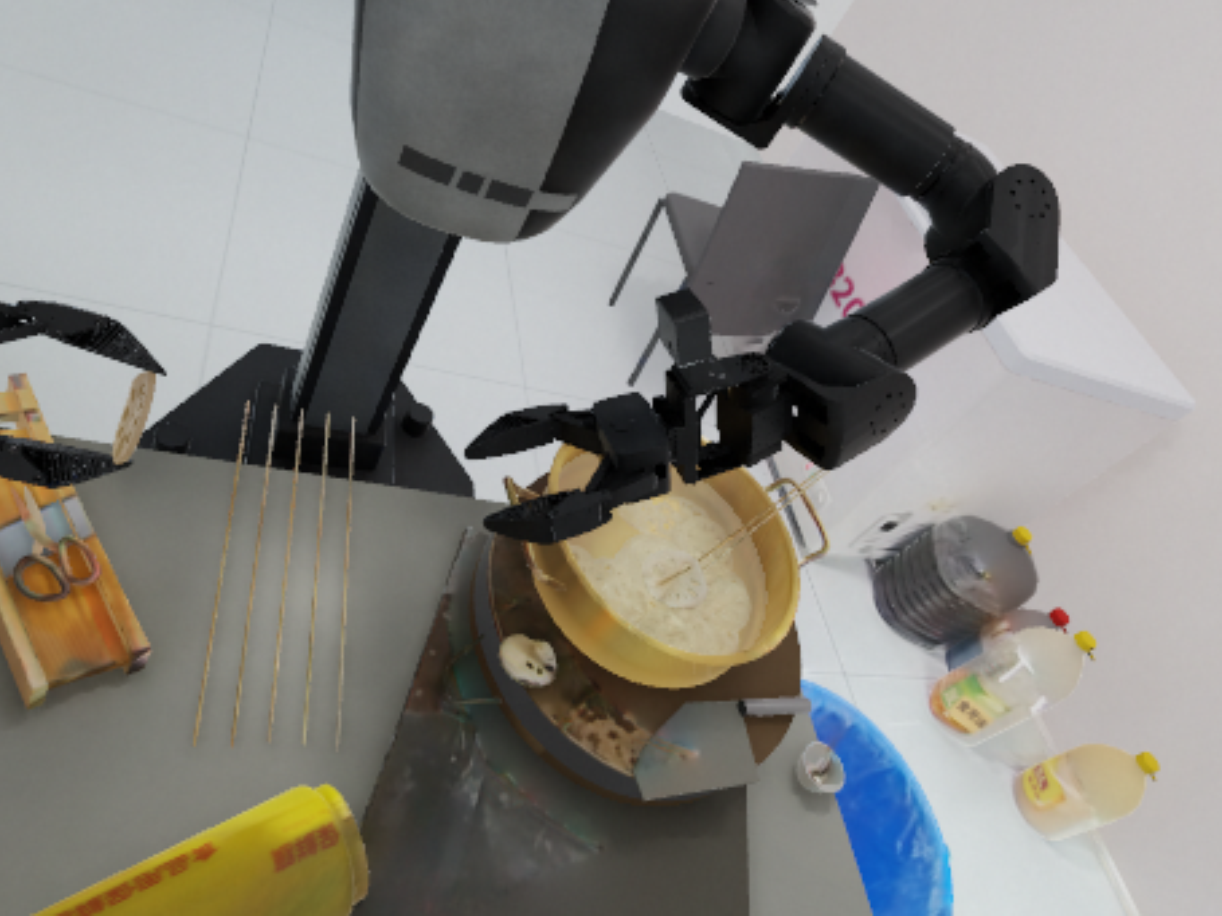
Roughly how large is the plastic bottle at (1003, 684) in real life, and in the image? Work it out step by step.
True size ≈ 46.1 cm
Edge pixels: (935, 719), (1095, 639)
Size in pixels = √((1095 - 935)² + (719 - 639)²) = 179 px
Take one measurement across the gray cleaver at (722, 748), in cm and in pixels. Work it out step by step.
True size ≈ 8.4 cm
Edge pixels: (715, 701), (728, 786)
Size in pixels = √((728 - 715)² + (786 - 701)²) = 86 px
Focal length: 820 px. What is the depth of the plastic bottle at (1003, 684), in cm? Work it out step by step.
Depth = focal length · true size / size in pixels = 820 · 46.1 / 179 = 211.2 cm
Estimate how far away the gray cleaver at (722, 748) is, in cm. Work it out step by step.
Depth = focal length · true size / size in pixels = 820 · 8.4 / 86 = 80.1 cm
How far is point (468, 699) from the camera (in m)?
0.805
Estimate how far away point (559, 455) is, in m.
0.880
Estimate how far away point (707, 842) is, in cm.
84.0
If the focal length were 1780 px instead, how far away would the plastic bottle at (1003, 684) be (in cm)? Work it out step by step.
Depth = focal length · true size / size in pixels = 1780 · 46.1 / 179 = 458.4 cm
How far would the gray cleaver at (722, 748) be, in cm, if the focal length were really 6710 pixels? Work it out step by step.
Depth = focal length · true size / size in pixels = 6710 · 8.4 / 86 = 655.4 cm
